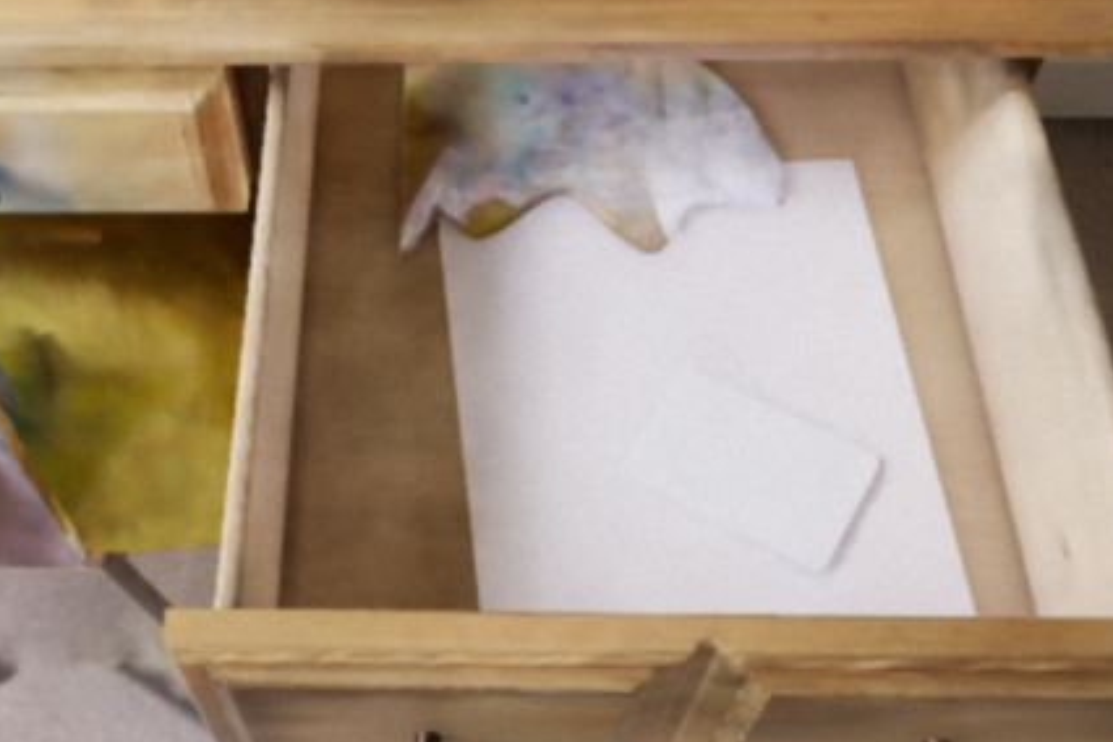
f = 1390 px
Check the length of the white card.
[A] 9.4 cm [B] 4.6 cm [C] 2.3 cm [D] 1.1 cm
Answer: A
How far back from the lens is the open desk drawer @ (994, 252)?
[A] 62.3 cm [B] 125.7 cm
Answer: A
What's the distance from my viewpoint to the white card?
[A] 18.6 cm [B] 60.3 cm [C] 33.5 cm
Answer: B
